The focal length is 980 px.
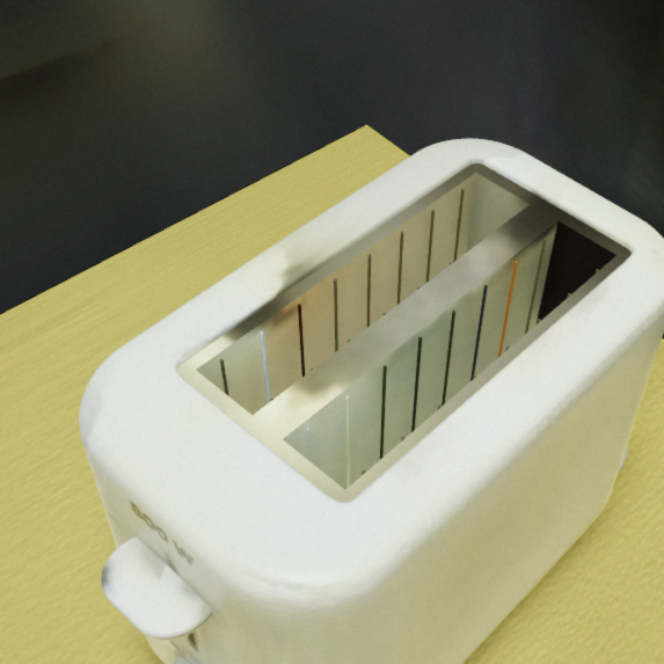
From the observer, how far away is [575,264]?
39.6 cm

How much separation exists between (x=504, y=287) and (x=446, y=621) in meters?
0.132

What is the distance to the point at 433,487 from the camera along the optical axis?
0.301 meters

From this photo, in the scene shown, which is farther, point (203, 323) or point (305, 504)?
point (203, 323)

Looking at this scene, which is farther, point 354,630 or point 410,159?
point 410,159

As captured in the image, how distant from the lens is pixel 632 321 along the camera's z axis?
35.1 centimetres

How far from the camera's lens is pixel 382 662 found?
0.331 metres

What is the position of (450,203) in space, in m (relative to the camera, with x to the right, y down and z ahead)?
(0.049, -0.053, 0.408)

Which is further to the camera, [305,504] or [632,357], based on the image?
[632,357]

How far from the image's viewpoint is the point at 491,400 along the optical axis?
32.4 centimetres

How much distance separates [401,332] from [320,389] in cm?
3.9

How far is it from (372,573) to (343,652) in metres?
0.040

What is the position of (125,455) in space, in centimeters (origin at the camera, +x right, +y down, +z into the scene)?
(-6.5, 3.9, 31.3)

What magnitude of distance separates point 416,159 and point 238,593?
0.205 metres

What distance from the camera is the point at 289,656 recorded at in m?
0.306

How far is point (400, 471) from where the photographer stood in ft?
1.001

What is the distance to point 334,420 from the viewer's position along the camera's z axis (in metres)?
0.338

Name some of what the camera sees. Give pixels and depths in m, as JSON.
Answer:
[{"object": "white toaster", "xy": [337, 493], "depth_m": 0.304}]
